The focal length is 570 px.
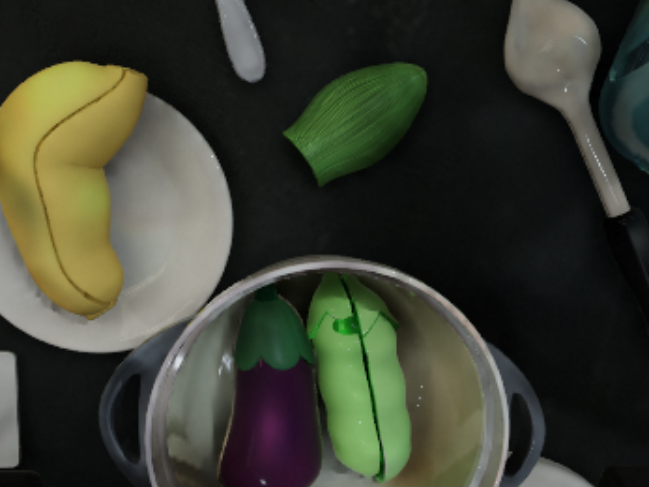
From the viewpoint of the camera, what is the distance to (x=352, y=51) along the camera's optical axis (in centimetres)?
22.1

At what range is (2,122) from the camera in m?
0.18

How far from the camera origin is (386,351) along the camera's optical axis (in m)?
0.20

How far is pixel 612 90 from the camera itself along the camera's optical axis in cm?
20.7

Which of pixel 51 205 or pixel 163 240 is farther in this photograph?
pixel 163 240

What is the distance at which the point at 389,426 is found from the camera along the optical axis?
0.680 ft

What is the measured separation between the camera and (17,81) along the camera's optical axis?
21.5 cm

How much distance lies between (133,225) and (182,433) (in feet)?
0.26

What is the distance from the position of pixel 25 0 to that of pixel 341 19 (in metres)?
0.12

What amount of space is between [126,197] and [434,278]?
0.415 feet

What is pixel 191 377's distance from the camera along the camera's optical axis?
21.6cm

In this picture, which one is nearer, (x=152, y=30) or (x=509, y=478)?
(x=509, y=478)

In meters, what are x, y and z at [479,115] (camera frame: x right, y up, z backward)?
(0.062, 0.051, -0.227)

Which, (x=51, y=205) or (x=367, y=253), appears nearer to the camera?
(x=51, y=205)

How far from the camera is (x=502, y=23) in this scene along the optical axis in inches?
8.79

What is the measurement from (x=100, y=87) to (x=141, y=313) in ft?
0.28

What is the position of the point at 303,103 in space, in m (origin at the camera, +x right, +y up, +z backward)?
(-0.008, 0.054, -0.222)

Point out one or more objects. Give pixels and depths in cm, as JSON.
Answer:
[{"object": "toy eggplant", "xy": [288, 422], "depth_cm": 20.3}, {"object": "toy pea pod", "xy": [356, 336], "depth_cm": 20.4}, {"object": "toy banana", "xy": [72, 141], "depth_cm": 18.1}, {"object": "toy spoon", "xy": [562, 40], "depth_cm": 21.0}]
